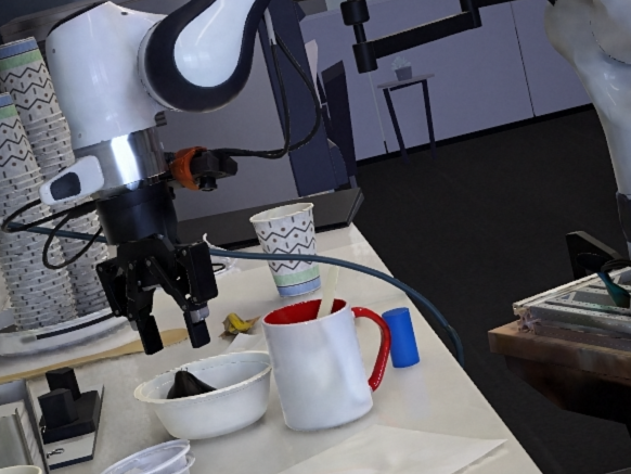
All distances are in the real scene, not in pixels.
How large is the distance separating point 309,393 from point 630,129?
19.38 inches

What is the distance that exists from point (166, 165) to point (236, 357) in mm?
234

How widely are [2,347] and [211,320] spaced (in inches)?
11.76

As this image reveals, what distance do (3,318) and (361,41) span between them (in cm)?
67.6

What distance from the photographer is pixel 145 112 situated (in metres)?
1.61

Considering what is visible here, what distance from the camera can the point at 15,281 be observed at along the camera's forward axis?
7.304 feet

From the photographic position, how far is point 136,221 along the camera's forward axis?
160.1 centimetres

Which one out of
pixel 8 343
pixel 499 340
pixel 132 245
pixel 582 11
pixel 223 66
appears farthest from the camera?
pixel 8 343

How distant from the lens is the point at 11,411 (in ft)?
5.06

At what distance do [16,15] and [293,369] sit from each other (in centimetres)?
202.6

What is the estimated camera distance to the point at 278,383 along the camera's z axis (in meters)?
1.59

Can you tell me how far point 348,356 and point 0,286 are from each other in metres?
1.26

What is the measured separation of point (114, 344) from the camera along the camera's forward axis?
218.1 cm

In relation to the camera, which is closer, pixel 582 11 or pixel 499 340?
pixel 582 11

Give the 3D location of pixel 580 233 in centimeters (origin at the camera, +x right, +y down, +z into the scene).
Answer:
(35.1, -0.4, 215.7)

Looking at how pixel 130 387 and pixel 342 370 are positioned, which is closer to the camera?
pixel 342 370

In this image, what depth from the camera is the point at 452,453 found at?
1413 mm

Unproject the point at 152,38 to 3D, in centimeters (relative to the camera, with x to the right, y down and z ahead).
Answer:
(-15.3, -18.6, 152.6)

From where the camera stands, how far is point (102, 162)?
1.59 m

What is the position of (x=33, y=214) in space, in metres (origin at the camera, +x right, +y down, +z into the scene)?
(-0.385, -0.031, 2.211)

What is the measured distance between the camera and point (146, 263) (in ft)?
5.32

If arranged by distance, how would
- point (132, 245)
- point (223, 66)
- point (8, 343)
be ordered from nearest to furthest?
point (223, 66) → point (132, 245) → point (8, 343)

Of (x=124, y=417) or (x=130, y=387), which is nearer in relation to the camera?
(x=124, y=417)
